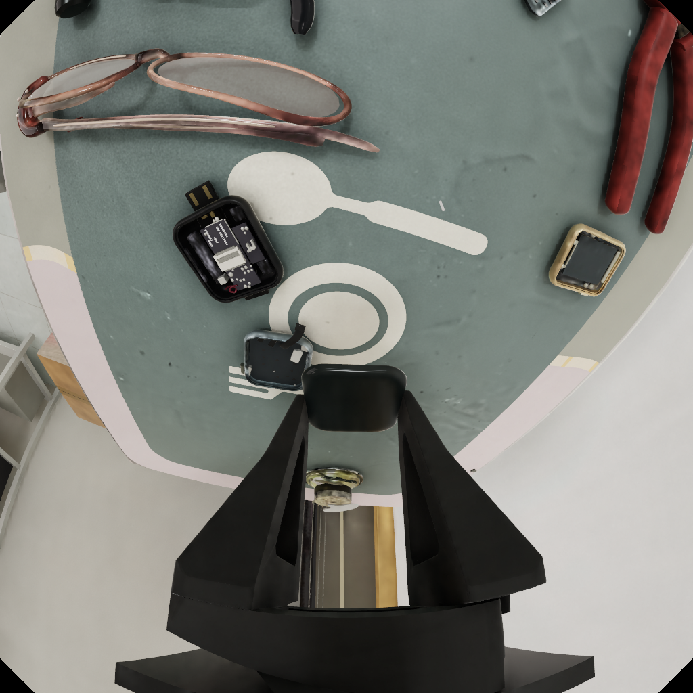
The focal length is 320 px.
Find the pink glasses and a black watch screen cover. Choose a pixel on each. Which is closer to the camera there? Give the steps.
Pink glasses: at (203, 74), depth: about 6.7 cm
Black watch screen cover: at (354, 392), depth: about 10.9 cm
Depths: 6.7 < 10.9
Answer: pink glasses
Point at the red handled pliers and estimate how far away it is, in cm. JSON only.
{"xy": [631, 136], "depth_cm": 7.4}
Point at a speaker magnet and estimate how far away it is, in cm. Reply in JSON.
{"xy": [320, 479], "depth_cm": 30.2}
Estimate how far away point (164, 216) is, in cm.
12.2
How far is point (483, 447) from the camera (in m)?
0.279
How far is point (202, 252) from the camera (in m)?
0.130
